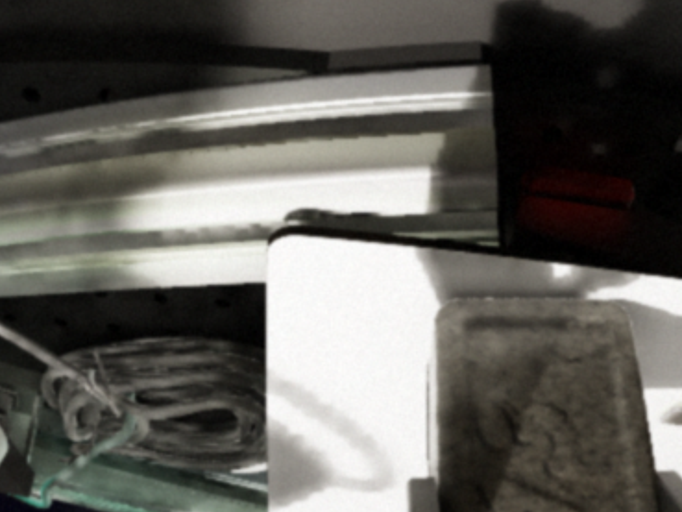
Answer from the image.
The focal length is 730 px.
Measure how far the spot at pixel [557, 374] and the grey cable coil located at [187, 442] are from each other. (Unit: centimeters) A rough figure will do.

24

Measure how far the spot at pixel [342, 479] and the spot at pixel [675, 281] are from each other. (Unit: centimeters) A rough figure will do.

17

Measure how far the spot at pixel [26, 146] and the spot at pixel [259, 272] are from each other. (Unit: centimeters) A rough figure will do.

8

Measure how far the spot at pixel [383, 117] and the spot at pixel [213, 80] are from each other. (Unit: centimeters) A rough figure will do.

5

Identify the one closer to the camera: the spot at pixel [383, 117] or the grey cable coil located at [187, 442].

spot at pixel [383, 117]

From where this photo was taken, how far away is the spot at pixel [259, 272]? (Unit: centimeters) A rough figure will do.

20

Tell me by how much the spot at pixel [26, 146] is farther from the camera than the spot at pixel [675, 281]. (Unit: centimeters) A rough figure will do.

3

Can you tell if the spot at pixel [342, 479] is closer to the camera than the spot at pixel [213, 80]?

No

